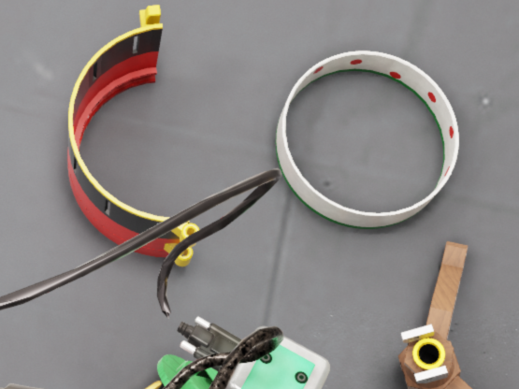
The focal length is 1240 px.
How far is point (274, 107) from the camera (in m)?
0.936
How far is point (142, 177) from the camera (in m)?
0.914
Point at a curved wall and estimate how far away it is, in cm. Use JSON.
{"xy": [92, 199], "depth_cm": 85.2}
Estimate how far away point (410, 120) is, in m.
0.936
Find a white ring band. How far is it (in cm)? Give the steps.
Location: (391, 68)
Endpoints: (332, 221), (402, 60)
Size in the image = √((402 - 332)² + (221 - 60)²) = 176 px
Actual size ≈ 13.4 cm
Depth = focal length × actual size / size in the image = 1240 × 13.4 / 176 = 94.4 cm
